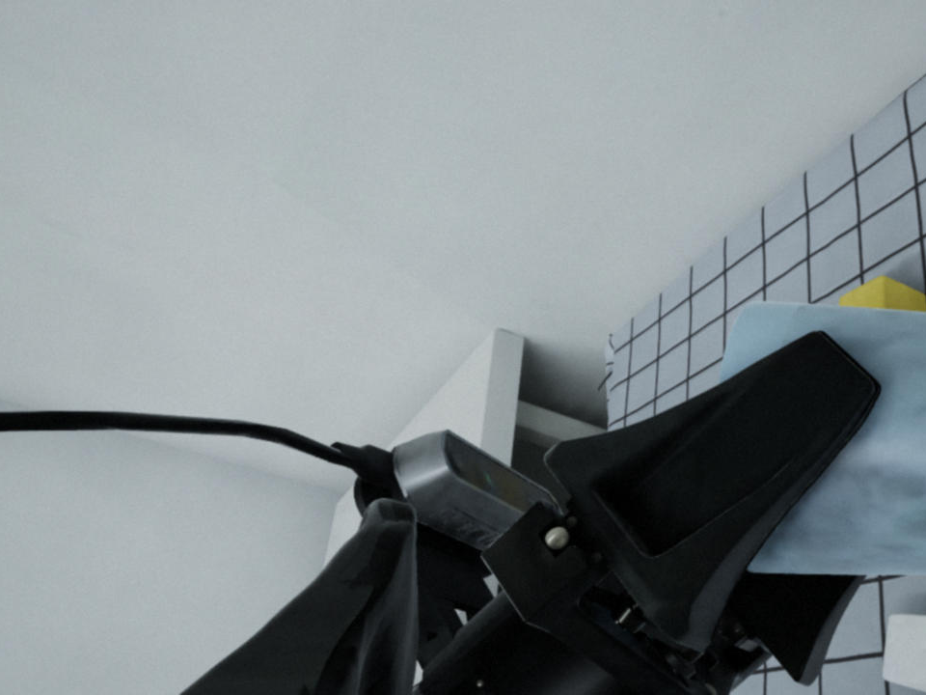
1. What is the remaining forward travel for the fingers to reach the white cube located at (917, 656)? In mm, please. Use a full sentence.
The along-axis distance from the fingertips to the white cube located at (917, 656) works out to 255 millimetres.
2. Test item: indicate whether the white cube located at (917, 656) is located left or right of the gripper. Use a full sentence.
To center on the white cube located at (917, 656), the arm must translate right.
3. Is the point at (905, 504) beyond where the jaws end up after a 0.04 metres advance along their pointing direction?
Yes
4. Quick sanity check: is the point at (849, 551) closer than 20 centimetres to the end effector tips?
Yes
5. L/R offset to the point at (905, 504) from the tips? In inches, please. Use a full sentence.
To line the gripper up with the point at (905, 504), it needs to move 1.9 inches to the right.
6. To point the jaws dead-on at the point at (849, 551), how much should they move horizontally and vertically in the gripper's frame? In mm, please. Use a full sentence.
The sideways and vertical offset from the gripper's axis to the point at (849, 551) is 41 millimetres to the right and 56 millimetres down.
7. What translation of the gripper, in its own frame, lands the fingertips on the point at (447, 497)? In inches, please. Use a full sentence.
Using the gripper's own axes, the move from the fingertips to the point at (447, 497) is 2.4 inches to the left, 2.9 inches down and 5.8 inches forward.
